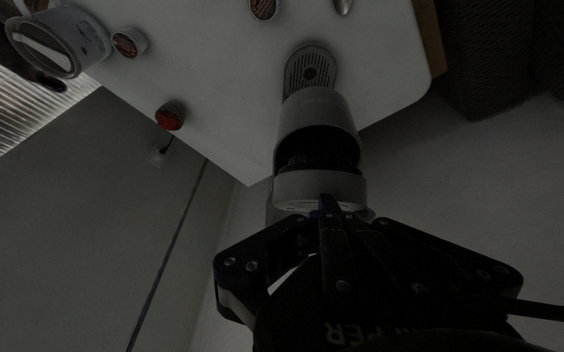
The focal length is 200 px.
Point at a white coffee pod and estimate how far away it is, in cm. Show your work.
Position in the image: (128, 48)
Endpoints: (119, 54), (136, 28)
Span in pixels = sqrt((136 - 119)^2 + (54 - 28)^2) = 31 px
True span ≈ 5.9 cm
Depth = focal length * true span / span in pixels = 200 * 5.9 / 31 = 38.1 cm
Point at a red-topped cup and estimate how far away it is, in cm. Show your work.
Position in the image: (174, 108)
Endpoints: (160, 127), (183, 104)
Span in pixels = sqrt((183 - 160)^2 + (127 - 104)^2) = 33 px
True span ≈ 8.0 cm
Depth = focal length * true span / span in pixels = 200 * 8.0 / 33 = 48.5 cm
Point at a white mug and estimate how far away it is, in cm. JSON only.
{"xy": [59, 17], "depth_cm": 33.6}
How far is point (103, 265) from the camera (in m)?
0.65
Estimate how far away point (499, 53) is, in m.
0.43
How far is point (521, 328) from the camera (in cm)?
34.2
